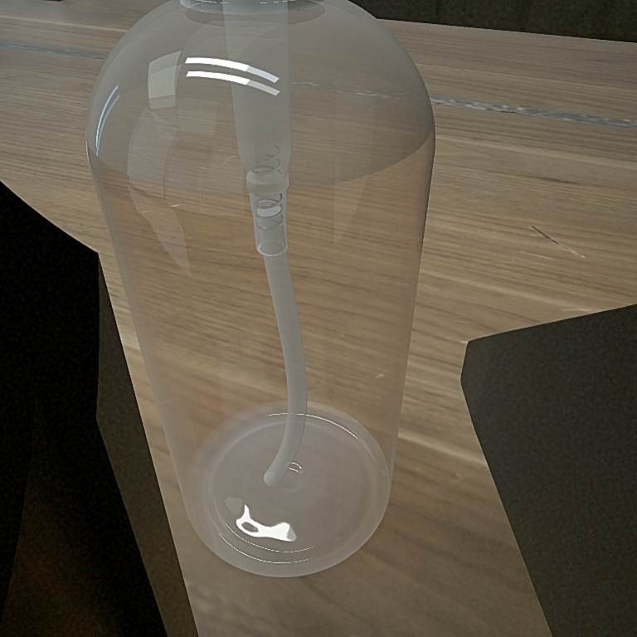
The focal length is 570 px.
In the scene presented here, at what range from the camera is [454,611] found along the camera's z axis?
0.17 metres

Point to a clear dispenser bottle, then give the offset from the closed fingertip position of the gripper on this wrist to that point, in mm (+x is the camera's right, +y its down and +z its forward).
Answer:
(239, 199), offset (-7, -28, -34)

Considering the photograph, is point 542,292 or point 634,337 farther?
point 542,292

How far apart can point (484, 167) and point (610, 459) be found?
35.5 cm

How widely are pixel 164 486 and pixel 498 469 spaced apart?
0.435 ft

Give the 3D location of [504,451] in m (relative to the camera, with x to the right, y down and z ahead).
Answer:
(0.032, 0.023, 0.099)

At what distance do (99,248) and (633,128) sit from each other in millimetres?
401

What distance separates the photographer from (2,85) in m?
0.53

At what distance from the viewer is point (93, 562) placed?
20 millimetres

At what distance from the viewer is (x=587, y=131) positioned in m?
0.44

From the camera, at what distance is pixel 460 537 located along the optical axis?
0.18 metres

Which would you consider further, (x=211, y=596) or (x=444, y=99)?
(x=444, y=99)

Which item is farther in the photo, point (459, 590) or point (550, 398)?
point (459, 590)

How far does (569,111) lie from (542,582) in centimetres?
47.2

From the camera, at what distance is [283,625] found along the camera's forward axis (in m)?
0.16

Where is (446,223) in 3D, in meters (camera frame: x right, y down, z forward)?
(0.075, -0.056, 0.333)

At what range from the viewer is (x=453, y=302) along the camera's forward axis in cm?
27.6

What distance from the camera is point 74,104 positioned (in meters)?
0.49
